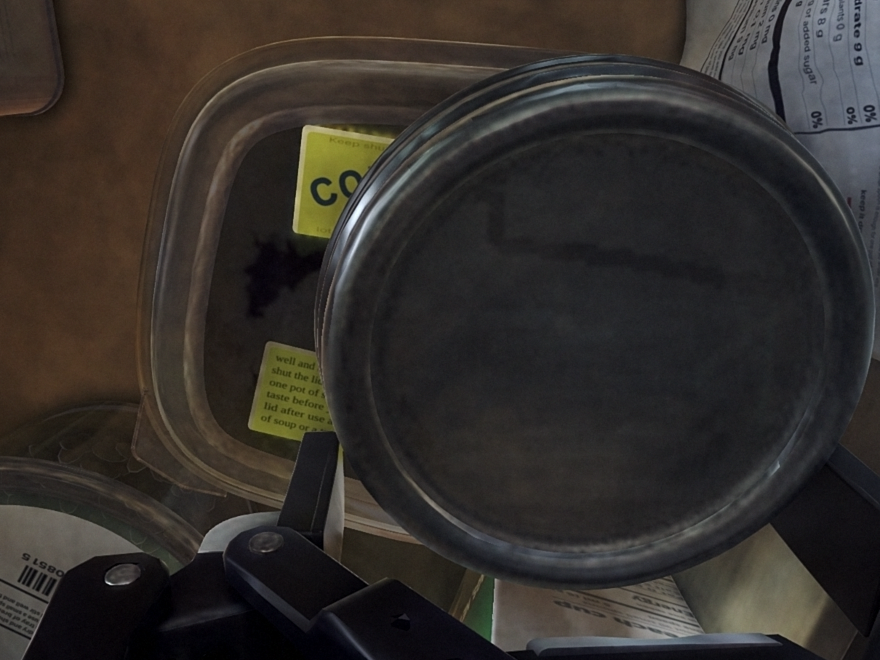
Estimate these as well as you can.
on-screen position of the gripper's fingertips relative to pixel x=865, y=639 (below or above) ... above
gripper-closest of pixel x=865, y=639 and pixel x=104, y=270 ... pixel x=865, y=639
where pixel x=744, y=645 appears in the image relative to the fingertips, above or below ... below
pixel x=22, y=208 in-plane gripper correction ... left: 14 centimeters, up: 4 centimeters
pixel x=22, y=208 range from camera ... 24 centimeters
